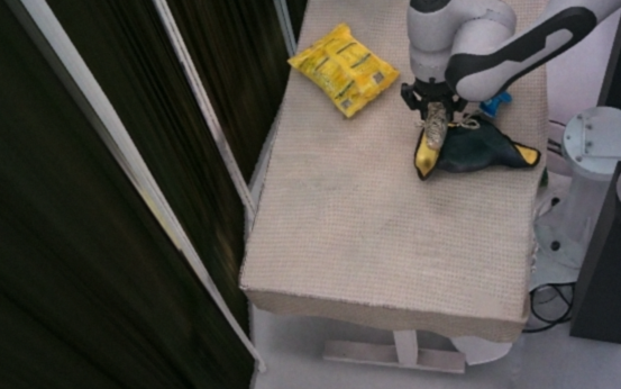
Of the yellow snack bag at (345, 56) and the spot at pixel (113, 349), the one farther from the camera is the yellow snack bag at (345, 56).
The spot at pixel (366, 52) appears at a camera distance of 1.90 m.
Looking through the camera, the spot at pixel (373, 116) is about 1.88 m away.
